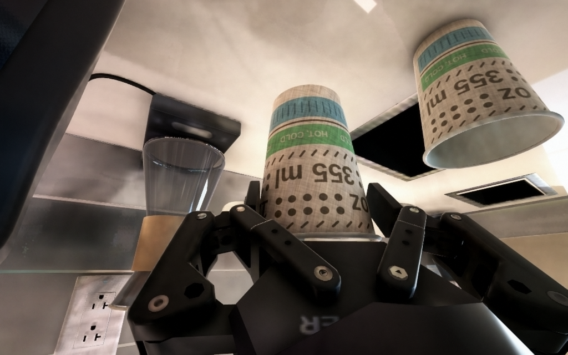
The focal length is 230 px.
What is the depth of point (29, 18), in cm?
8.3
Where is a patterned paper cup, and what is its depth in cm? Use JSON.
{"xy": [468, 113], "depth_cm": 16.7}
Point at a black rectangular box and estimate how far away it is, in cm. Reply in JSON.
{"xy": [179, 122], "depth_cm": 30.0}
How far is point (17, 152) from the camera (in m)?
0.081
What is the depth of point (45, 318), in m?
0.307
